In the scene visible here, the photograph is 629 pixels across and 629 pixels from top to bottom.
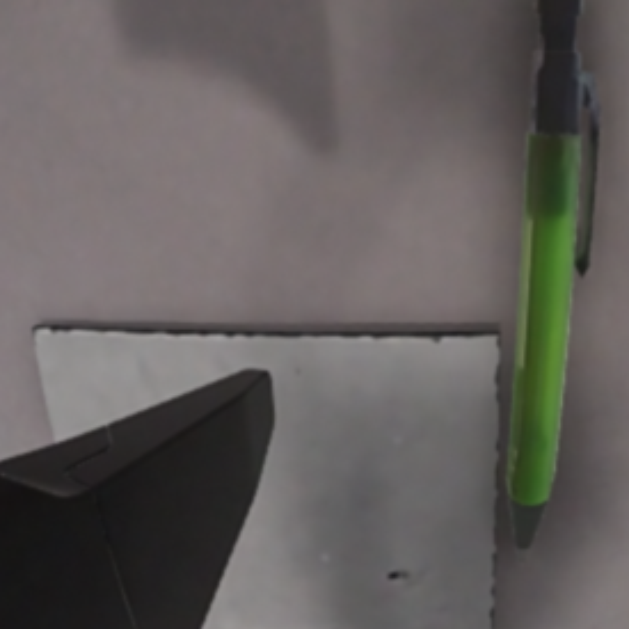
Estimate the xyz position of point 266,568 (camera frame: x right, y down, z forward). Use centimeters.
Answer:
(-1.7, 7.8, 19.9)

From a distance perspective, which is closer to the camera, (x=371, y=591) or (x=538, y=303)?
(x=538, y=303)

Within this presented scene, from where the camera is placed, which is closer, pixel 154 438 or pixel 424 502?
pixel 154 438

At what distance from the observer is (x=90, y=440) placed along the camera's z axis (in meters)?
0.078

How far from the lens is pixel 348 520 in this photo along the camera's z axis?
0.186m

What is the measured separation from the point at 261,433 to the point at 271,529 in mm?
96

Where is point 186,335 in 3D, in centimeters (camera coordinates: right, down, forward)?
(-3.4, 0.6, 17.6)

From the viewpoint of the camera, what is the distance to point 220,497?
0.093 metres

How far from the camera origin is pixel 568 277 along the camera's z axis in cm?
14.4

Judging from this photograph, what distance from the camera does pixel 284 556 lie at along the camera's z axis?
0.196 metres

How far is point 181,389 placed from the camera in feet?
0.597

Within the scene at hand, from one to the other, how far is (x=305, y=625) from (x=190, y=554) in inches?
5.49

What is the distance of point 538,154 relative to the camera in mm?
135

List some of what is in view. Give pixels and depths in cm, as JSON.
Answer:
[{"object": "green pencil", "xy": [536, 339], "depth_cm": 14.8}]

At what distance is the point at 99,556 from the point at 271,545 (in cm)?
13.7

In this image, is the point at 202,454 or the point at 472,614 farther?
the point at 472,614

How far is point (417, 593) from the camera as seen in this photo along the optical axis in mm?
192

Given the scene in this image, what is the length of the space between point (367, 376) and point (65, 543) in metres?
0.115
